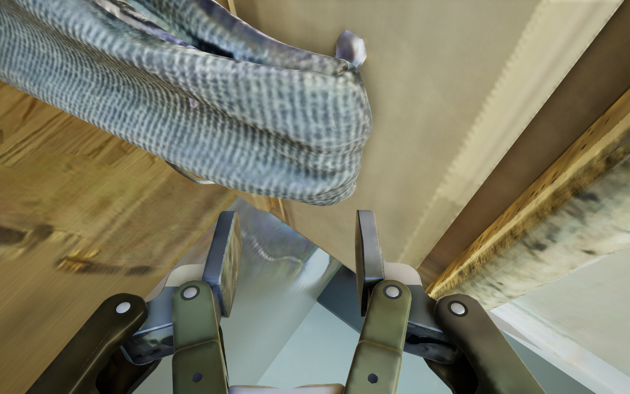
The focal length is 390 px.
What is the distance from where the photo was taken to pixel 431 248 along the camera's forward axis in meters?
0.264

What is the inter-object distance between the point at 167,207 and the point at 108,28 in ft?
4.713

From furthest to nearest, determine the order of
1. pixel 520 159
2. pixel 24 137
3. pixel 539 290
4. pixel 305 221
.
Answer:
pixel 539 290 > pixel 24 137 > pixel 305 221 > pixel 520 159

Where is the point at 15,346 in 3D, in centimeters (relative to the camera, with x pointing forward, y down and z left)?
(123.6, 47.9, 95.6)

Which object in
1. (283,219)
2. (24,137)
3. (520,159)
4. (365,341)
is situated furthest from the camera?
(24,137)

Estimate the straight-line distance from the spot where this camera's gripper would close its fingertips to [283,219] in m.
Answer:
0.301

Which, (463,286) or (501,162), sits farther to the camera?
(463,286)

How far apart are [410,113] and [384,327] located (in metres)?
0.091

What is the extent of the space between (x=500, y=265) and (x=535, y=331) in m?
1.745

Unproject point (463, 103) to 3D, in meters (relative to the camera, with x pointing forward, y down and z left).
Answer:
(0.139, -0.034, -0.054)

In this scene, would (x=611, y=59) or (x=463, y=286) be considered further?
(x=463, y=286)

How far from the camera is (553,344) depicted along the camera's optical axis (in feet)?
5.224

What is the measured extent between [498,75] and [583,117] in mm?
35

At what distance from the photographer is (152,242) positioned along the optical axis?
1545 millimetres

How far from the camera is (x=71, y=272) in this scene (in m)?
1.260

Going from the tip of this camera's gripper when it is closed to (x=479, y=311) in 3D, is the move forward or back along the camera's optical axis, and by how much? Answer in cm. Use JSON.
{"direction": "back", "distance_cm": 5.1}

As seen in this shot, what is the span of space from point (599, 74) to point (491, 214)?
97 mm

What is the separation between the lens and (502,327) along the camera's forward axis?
1.720 metres

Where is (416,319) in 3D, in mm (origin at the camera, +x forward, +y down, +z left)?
(117, 37, -31)

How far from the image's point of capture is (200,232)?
182.4 cm

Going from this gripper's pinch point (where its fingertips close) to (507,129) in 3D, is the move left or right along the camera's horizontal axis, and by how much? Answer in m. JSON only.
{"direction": "right", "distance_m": 0.078}

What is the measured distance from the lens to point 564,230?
0.133m

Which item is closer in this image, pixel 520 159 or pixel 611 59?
pixel 611 59

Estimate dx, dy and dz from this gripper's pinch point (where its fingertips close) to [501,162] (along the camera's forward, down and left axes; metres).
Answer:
(0.004, -0.027, -0.088)

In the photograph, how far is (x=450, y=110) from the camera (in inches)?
5.72

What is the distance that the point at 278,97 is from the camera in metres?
0.149

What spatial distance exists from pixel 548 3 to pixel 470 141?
61 mm
